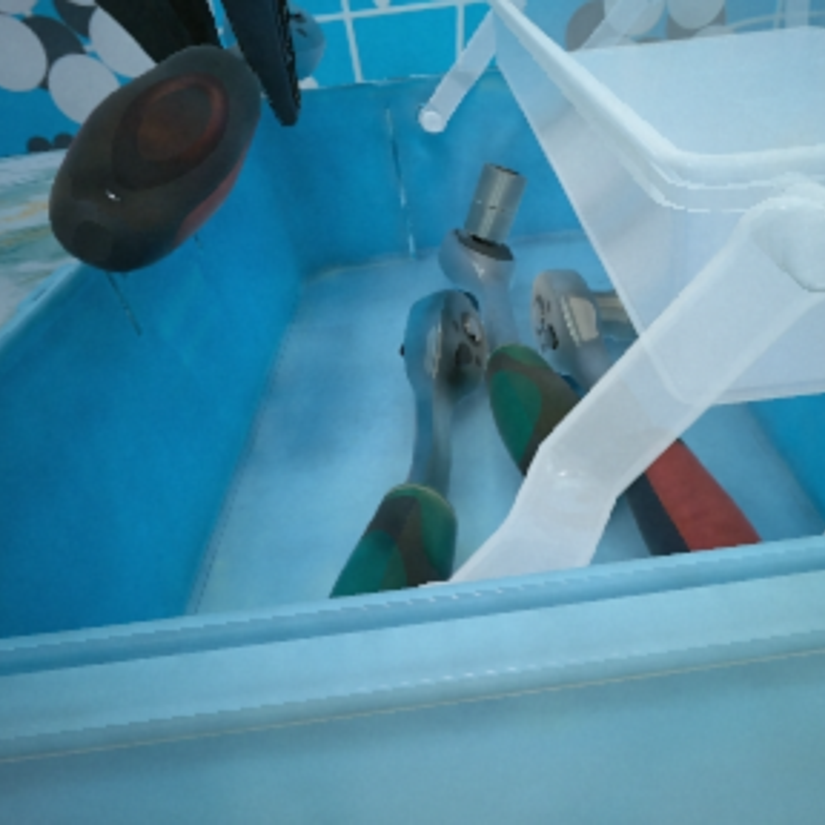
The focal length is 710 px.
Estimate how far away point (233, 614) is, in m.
0.060
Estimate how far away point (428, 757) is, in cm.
7.4
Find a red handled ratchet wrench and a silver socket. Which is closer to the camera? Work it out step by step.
Red handled ratchet wrench: pixel (147, 170), depth: about 11.3 cm
Silver socket: pixel (502, 201), depth: about 25.0 cm
Depths: 11.3 < 25.0
Answer: red handled ratchet wrench
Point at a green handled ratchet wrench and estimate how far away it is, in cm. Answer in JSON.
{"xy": [408, 522], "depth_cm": 13.4}
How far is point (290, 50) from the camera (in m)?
0.181
